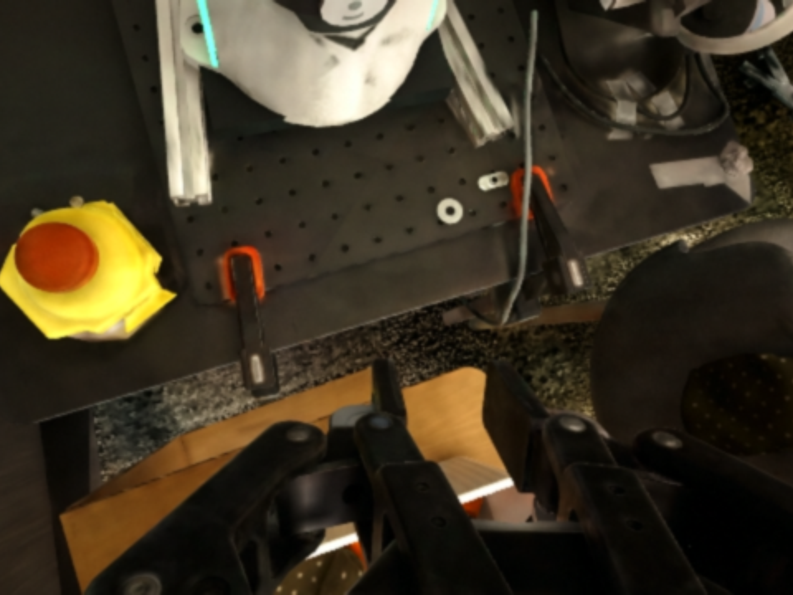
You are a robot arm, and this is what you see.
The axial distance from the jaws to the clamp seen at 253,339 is 17.8 cm.
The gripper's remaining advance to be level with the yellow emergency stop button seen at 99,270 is 16.2 cm.
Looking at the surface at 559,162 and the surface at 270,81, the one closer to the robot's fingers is the surface at 270,81.
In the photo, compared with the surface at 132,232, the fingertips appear lower.
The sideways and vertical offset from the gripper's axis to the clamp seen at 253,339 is 8.7 cm to the left and 5.4 cm down.
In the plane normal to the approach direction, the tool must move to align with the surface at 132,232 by 16.1 cm to the left and 1.5 cm up.
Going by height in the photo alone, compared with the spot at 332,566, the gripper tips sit higher.
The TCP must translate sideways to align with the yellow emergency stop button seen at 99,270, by 17.4 cm to the left.
